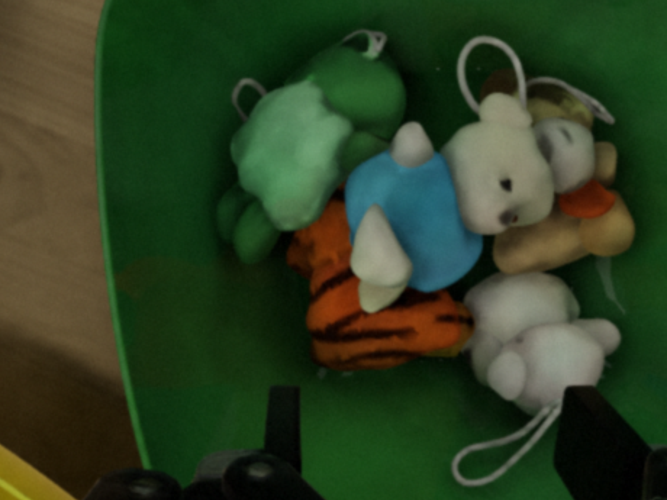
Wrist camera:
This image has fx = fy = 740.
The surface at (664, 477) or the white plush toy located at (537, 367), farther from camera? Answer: Checking the surface at (664, 477) against the white plush toy located at (537, 367), the farther from the camera turns out to be the white plush toy located at (537, 367).
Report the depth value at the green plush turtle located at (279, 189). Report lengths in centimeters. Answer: The camera sees the green plush turtle located at (279, 189) at a depth of 21.9 cm.
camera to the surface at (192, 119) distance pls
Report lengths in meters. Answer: In this image, the depth of the surface at (192, 119) is roughly 0.222 m.
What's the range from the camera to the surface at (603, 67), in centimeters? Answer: The camera is separated from the surface at (603, 67) by 24.5 cm.
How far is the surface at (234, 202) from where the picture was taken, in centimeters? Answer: In camera coordinates, the surface at (234, 202) has a depth of 23.0 cm.
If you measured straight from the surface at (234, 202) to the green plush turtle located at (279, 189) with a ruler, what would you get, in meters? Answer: The direct distance between the surface at (234, 202) and the green plush turtle located at (279, 189) works out to 0.019 m.
